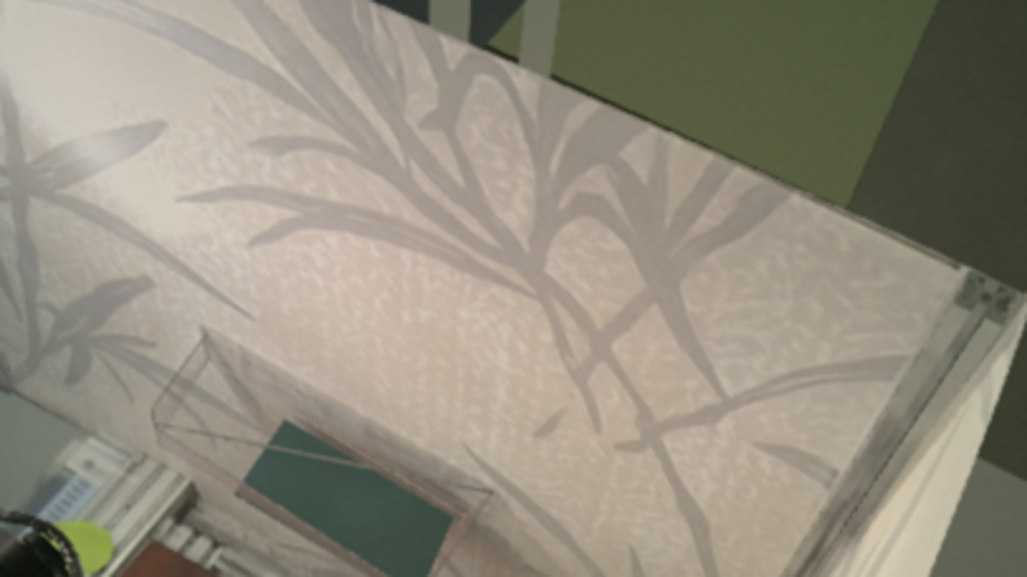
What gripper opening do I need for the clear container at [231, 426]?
0.12 m
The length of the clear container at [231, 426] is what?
0.34 m
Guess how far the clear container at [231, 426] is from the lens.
1.31 m
